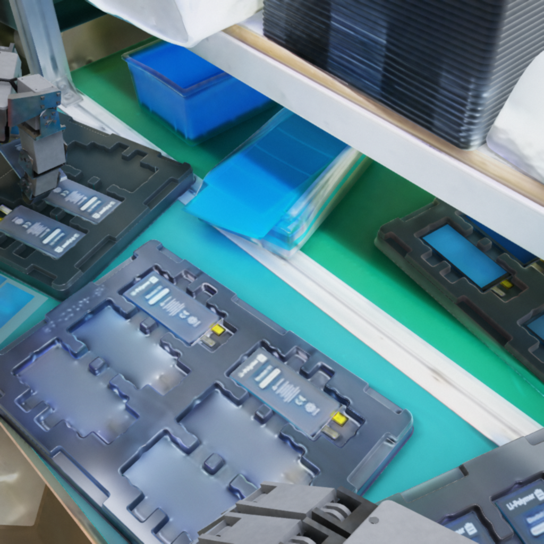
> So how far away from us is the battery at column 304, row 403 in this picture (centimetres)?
Approximately 61.1 centimeters.
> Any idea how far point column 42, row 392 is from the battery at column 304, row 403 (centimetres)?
Approximately 23.6 centimeters.
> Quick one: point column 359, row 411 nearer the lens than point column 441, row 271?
Yes.
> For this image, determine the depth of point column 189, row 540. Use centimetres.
Approximately 52.5 centimeters.
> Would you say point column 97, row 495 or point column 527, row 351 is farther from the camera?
Point column 527, row 351.
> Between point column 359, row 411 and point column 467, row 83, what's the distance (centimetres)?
Approximately 28.7 centimeters.
